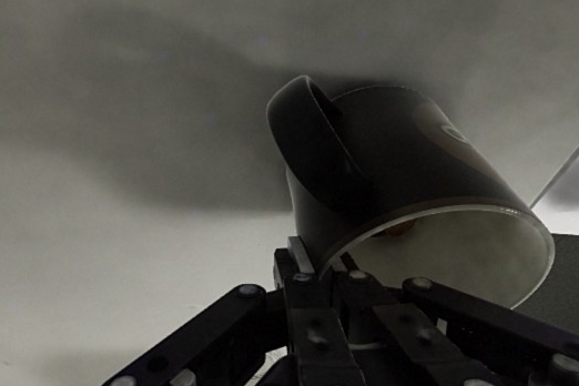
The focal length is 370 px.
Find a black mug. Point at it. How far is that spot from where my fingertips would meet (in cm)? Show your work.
Where the fingertips would meet: at (305, 257), depth ≈ 16.8 cm
Black mug: at (476, 224), depth ≈ 17.5 cm
Ahead = object depth − fingertip depth = 17.5 − 16.8 = 0.7 cm
Right of the fingertips ≈ 8.2 cm
Down from the fingertips ≈ -1.4 cm
Straight-line distance = √(ahead² + right² + down²) = √(0.7² + 8.2² + (-1.4)²) = 8.3 cm
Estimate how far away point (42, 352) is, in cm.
35.3
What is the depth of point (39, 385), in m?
0.402
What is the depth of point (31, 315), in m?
0.312
